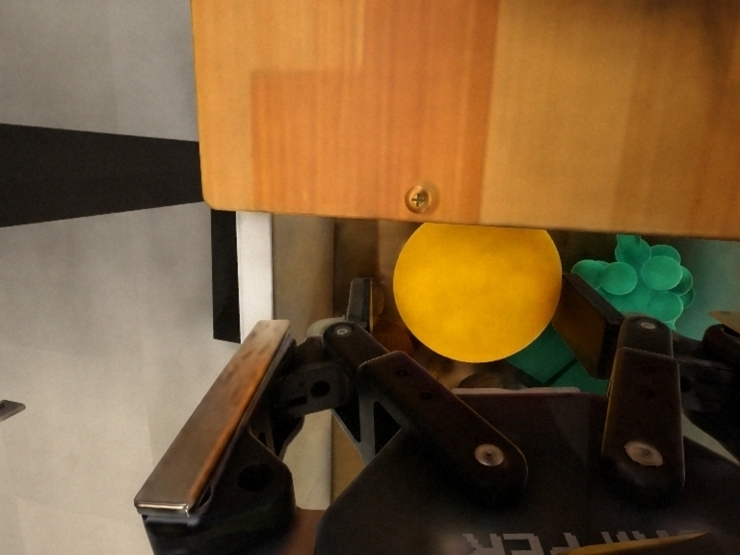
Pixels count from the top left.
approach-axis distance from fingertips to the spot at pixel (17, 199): 196 mm
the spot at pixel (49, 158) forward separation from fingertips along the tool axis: 233 mm
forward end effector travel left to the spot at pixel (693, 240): 23 mm
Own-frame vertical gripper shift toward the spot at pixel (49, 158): up
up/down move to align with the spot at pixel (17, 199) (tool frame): down 13 mm
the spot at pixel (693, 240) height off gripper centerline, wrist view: up 12 mm
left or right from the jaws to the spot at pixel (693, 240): right
